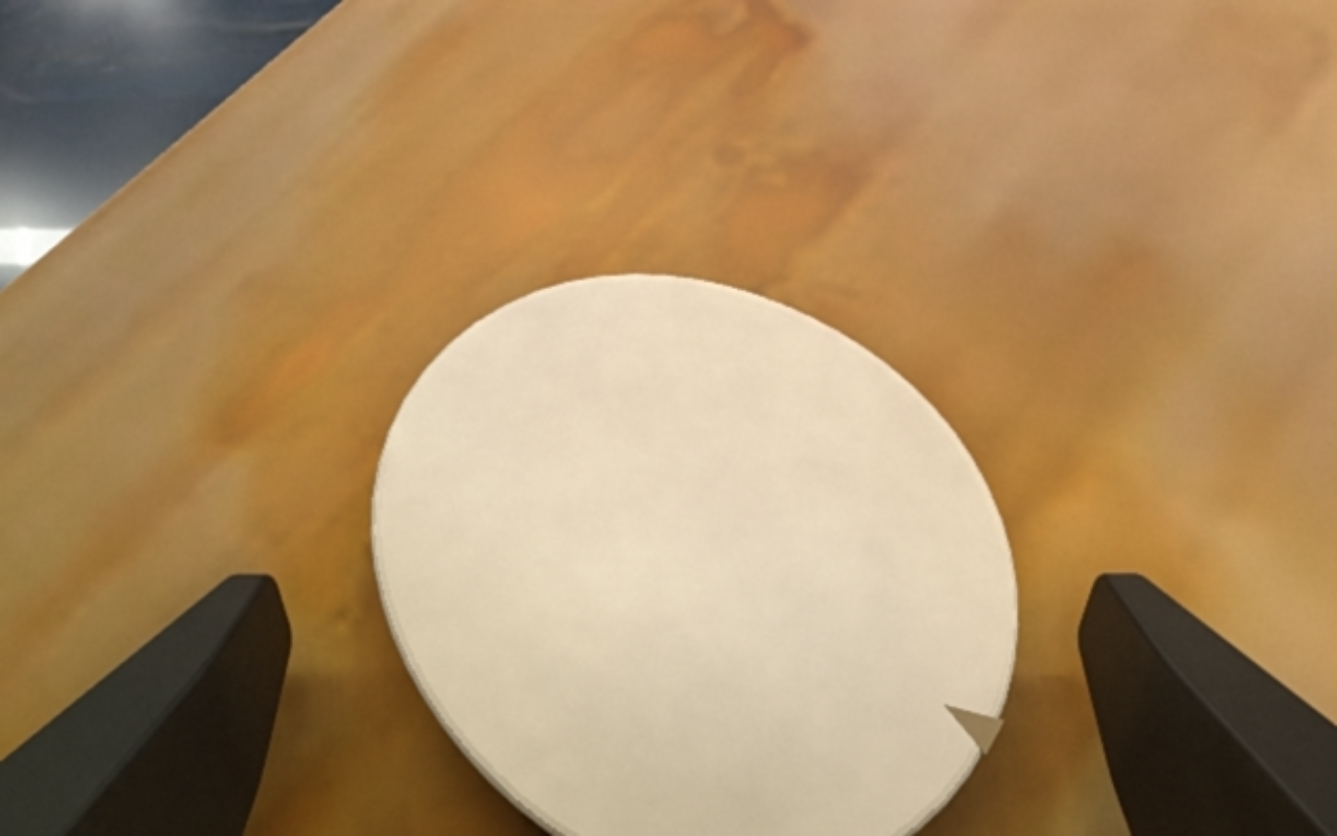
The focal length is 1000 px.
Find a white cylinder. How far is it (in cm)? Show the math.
Location: (732, 498)
Edge pixels: (374, 554), (1010, 554)
Span in pixels = 1010 - 374 = 636 px
Physical span ≈ 6.1 cm
Distance from the camera = focal length · physical span / span in pixels = 1000 · 6.1 / 636 = 9.6 cm
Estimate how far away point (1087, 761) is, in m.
0.11
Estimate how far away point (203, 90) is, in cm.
16.1
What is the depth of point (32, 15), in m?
0.17
